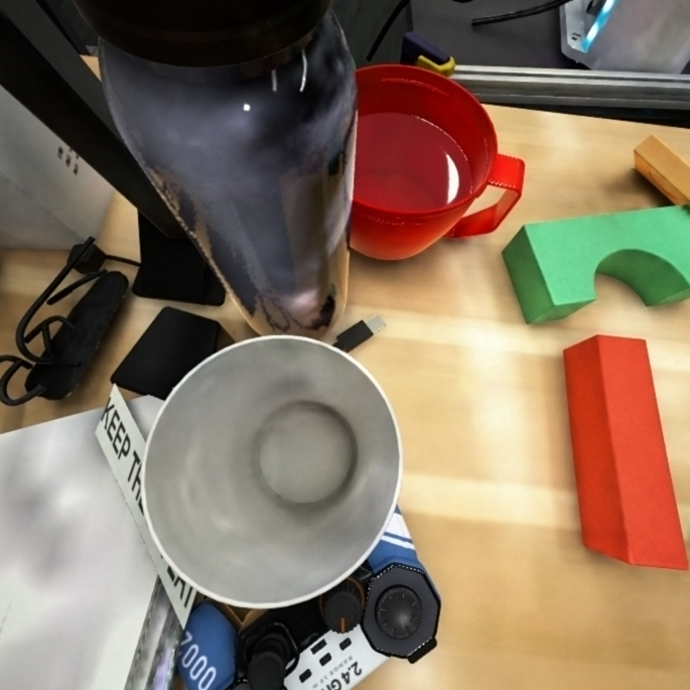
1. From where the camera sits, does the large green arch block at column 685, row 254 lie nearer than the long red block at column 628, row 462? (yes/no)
no
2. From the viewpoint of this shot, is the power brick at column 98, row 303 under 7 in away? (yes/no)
no
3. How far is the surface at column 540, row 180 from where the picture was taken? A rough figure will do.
roughly 13 in
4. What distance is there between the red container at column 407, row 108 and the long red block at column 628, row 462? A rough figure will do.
roughly 12 in
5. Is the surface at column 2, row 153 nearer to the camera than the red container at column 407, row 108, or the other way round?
the surface at column 2, row 153
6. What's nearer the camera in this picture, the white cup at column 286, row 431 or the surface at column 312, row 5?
the surface at column 312, row 5
